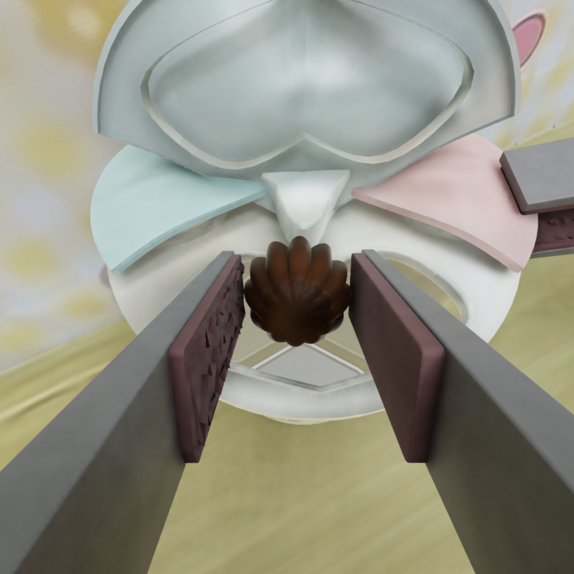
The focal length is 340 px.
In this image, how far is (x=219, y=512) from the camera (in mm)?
194

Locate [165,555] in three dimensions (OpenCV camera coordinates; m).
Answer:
(-0.067, 0.148, 0.186)

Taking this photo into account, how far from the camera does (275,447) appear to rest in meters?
0.209

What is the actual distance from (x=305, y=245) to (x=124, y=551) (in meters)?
0.069

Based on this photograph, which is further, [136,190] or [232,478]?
[232,478]

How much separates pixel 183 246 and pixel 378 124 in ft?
0.221

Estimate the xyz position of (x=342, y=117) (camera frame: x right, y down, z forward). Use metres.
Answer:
(0.015, -0.046, 0.091)

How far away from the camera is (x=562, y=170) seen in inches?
3.76

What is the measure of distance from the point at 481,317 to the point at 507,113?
54 mm

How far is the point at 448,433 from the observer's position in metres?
0.043

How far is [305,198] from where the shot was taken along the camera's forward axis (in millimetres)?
95

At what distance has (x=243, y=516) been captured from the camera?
194 mm

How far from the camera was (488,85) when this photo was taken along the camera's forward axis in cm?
8.4

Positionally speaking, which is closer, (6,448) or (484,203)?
(484,203)

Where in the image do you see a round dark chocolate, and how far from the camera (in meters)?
[290,305], 0.078 meters

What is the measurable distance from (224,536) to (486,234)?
0.204 meters

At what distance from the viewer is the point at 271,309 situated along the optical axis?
79 millimetres

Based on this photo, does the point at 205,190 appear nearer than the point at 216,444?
Yes
